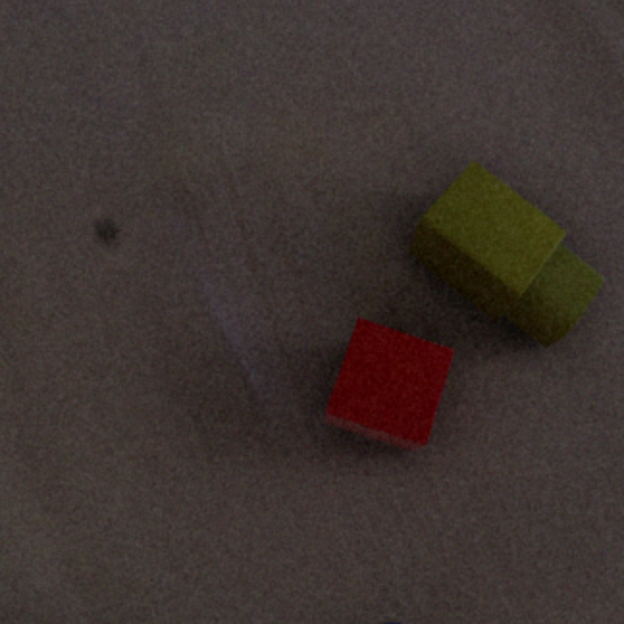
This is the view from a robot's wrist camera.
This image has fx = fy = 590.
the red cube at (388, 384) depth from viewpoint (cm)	17
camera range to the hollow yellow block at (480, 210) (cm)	18
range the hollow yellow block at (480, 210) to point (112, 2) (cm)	21
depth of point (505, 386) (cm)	20
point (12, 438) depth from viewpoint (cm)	20
